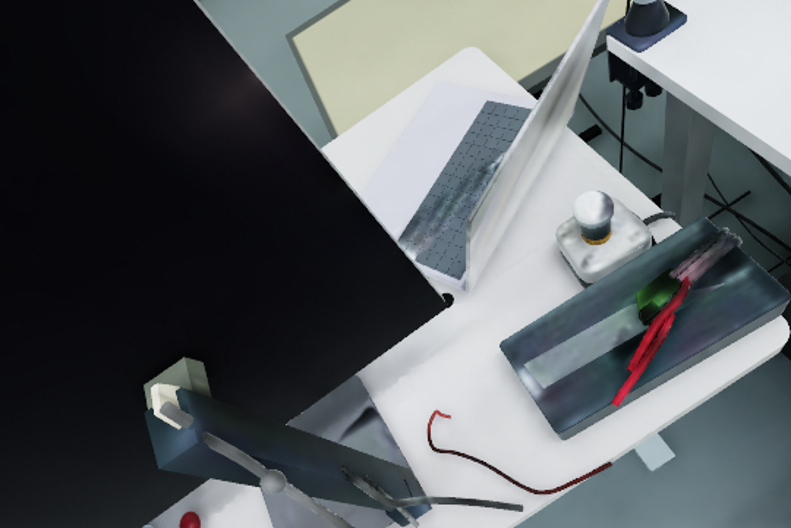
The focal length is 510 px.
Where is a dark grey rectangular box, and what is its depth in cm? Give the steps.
Pixel: (582, 364)
Opposite edges: (532, 396), (752, 258)
Size in the image = sqrt((752 - 532)^2 + (396 - 258)^2) = 260 px
Actual size ≈ 23.8 cm
Distance = focal length * actual size / size in the image = 510 * 23.8 / 260 = 46.7 cm
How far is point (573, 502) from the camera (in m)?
1.108
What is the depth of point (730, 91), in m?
0.565
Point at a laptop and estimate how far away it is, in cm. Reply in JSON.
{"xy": [459, 191], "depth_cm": 65.6}
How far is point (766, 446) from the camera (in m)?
1.034
